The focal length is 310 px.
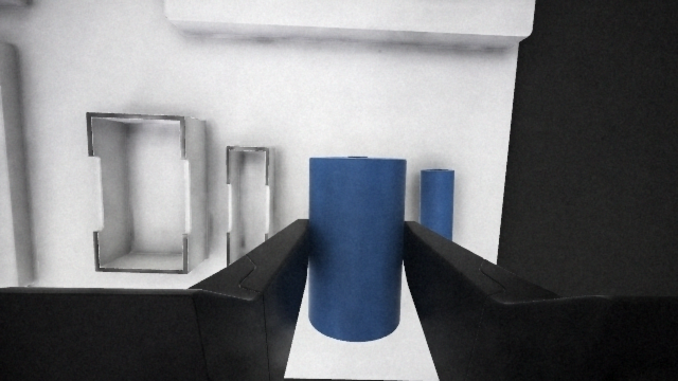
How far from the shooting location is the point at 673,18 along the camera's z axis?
0.149 m

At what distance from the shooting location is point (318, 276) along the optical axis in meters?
0.101

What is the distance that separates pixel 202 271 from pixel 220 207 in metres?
0.033

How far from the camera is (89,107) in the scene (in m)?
0.142

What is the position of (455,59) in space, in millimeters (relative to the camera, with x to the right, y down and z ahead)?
(53, -60, 143)

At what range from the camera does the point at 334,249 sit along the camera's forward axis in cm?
9.6

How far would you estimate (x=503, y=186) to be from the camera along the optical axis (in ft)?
0.493

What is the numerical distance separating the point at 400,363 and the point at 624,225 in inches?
5.31

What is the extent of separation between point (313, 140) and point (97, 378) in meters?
0.118

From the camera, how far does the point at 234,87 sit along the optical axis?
0.142 m

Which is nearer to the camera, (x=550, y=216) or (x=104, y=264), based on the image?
(x=104, y=264)

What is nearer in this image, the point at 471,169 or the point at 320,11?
the point at 320,11

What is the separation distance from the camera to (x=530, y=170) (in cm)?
15.6

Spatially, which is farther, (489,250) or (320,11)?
(489,250)

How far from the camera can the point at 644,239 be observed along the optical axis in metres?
0.162

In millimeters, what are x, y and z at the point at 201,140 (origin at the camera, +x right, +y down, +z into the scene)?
(-62, -23, 140)

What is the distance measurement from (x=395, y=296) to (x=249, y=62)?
116mm

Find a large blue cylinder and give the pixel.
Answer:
[337,286]
